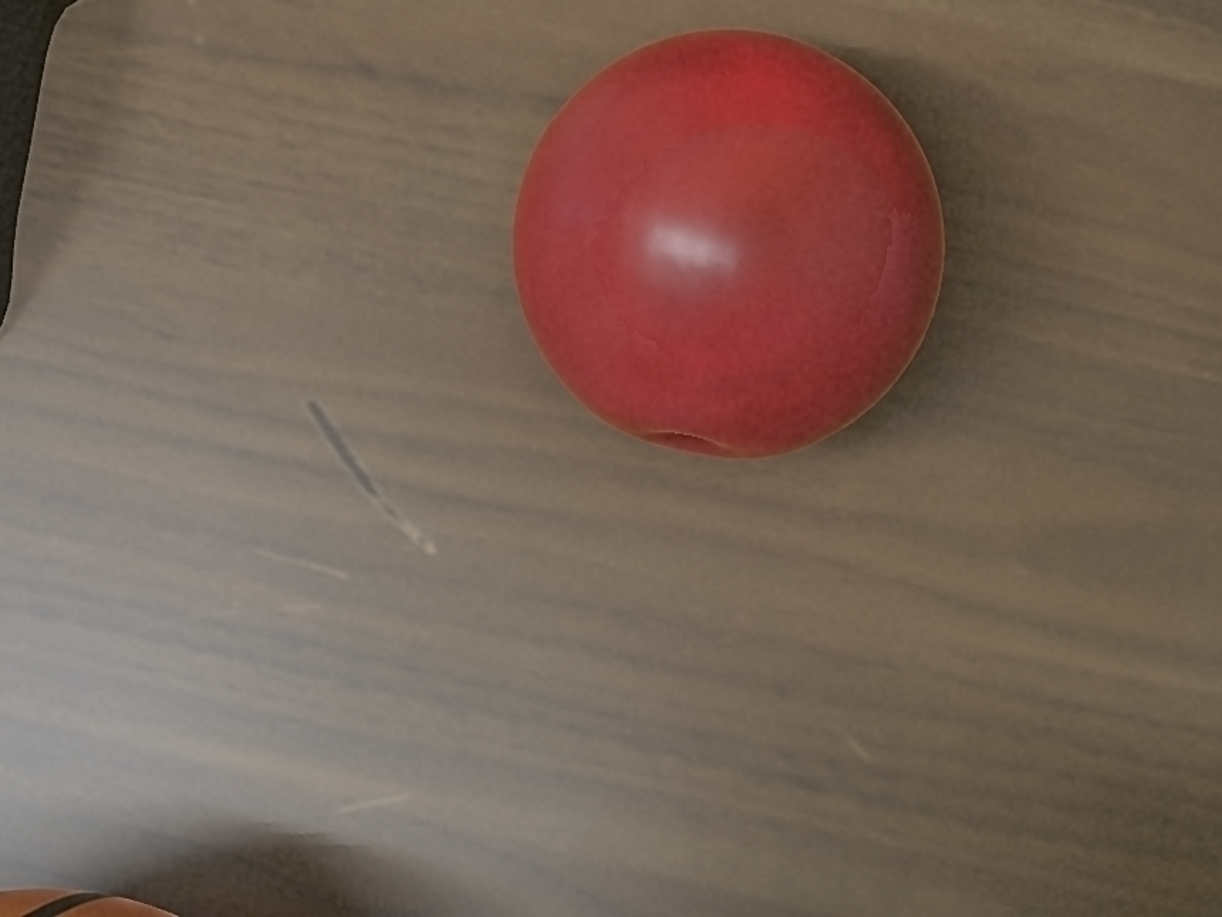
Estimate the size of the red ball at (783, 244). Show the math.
Physical size ≈ 7.5 cm
Opposite edges: (512, 244), (944, 244)
Apparent size = 944 − 512 = 432 px
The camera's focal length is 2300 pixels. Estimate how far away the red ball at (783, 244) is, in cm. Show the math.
Distance = focal length × physical size / apparent size = 2300 × 7.5 / 432 = 39.9 cm
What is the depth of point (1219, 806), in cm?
44.1
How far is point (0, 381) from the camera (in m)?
0.449
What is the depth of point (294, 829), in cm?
43.7
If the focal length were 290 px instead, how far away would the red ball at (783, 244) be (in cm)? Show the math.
Distance = focal length × physical size / apparent size = 290 × 7.5 / 432 = 5.0 cm
